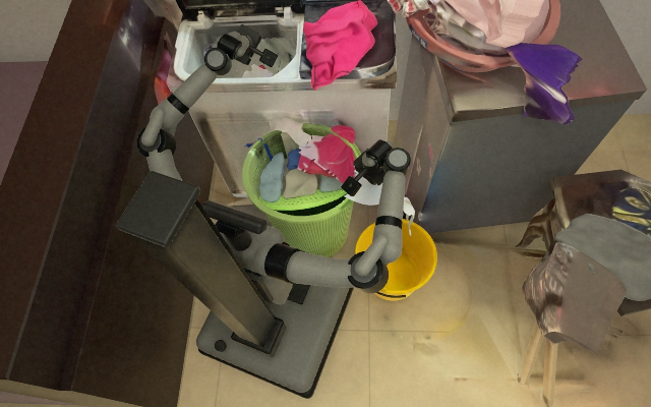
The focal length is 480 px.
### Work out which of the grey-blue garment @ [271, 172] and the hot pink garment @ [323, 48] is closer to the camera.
the hot pink garment

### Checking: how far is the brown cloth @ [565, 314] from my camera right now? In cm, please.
143 cm

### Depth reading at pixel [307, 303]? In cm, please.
183 cm

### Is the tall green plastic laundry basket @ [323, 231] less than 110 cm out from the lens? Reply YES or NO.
NO

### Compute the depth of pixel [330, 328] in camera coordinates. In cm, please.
180 cm

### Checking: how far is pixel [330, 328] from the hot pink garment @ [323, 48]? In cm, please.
100 cm

